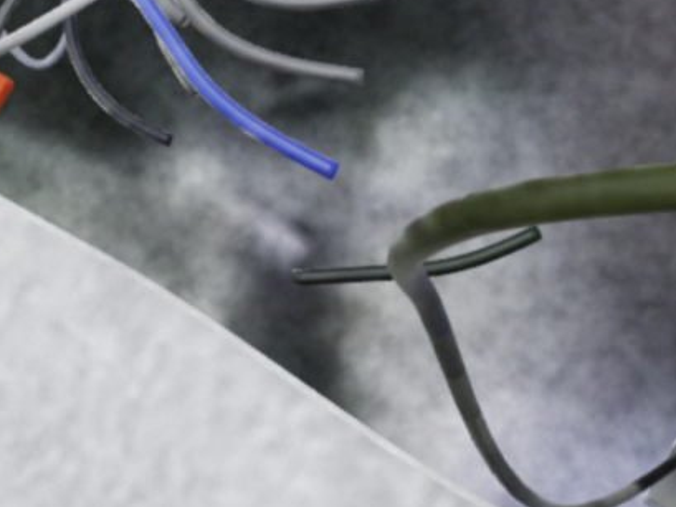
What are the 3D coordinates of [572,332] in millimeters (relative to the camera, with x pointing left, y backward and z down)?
(-146, -888, 49)

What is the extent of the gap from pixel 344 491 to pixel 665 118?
2.587 feet

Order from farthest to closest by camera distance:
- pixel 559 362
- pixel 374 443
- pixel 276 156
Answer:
pixel 276 156
pixel 559 362
pixel 374 443

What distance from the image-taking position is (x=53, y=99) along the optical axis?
97.4 cm

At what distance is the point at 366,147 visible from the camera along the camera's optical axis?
93.5 centimetres

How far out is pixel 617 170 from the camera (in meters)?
0.167

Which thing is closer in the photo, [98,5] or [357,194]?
[357,194]

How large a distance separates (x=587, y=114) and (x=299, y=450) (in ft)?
2.570

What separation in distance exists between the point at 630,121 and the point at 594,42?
0.196 ft

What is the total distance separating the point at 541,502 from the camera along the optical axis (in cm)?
50.8

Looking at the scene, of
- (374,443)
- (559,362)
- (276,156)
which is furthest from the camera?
(276,156)

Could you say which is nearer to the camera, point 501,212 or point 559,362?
point 501,212

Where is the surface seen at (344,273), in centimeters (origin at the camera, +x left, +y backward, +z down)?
(-0.2, -42.6, 0.6)

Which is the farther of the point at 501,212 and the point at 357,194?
the point at 357,194

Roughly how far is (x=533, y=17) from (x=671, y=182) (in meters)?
0.801

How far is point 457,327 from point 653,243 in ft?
0.439

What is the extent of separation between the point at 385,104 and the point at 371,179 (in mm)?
53

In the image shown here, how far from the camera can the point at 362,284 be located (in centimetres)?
91.2

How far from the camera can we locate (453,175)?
3.027ft

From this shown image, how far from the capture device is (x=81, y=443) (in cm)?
16.7

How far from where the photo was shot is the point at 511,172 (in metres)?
0.918

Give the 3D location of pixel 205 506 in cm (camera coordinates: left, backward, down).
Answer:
(1.5, -16.3, 2.9)

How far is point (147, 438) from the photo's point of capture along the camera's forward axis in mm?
166
